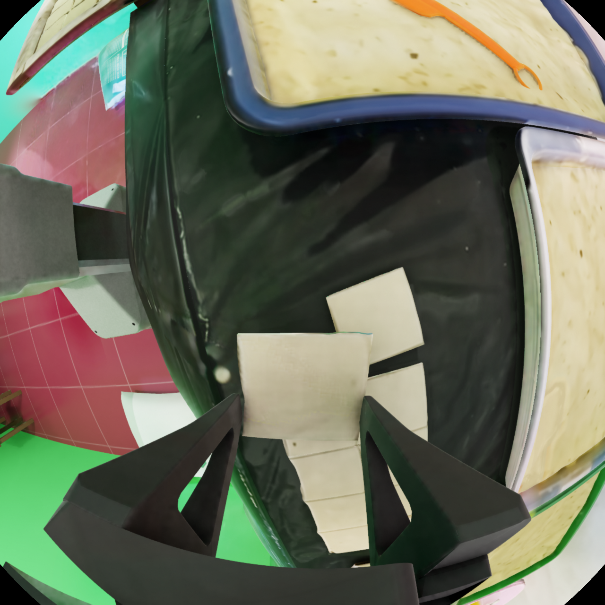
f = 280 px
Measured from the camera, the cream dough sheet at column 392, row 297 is 0.161 m away.
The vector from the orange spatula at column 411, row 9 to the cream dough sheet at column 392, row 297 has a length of 0.227 m.
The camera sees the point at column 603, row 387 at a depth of 0.151 m.
